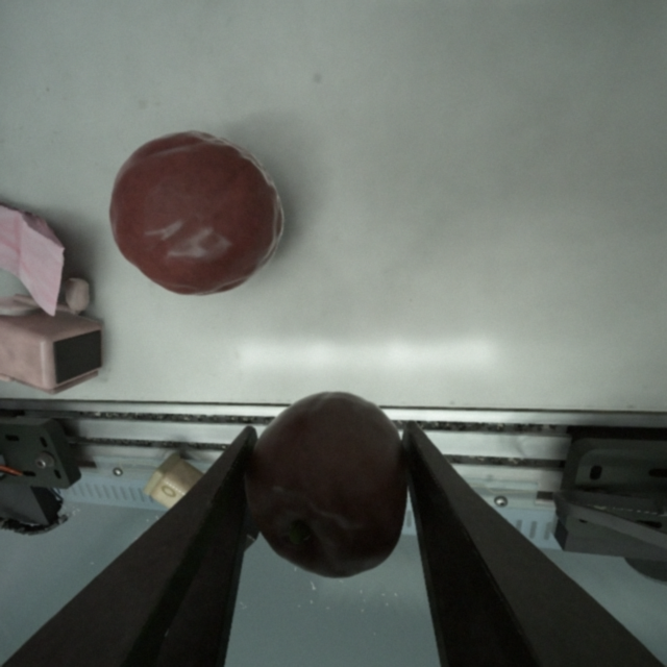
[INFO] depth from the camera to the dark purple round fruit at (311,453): 2.7 inches.
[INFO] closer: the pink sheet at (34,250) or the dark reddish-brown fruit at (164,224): The dark reddish-brown fruit.
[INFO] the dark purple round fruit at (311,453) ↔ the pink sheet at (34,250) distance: 9.1 inches.
